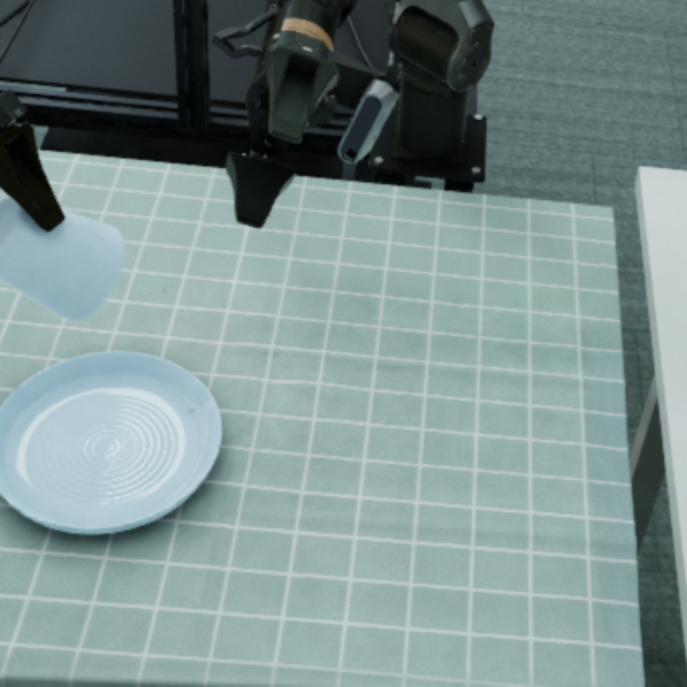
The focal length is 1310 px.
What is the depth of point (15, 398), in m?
1.079
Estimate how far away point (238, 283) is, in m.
1.234
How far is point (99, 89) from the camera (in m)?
1.473
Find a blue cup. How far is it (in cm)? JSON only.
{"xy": [67, 280], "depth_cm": 91.9}
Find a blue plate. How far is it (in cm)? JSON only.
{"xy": [143, 424], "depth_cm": 109.2}
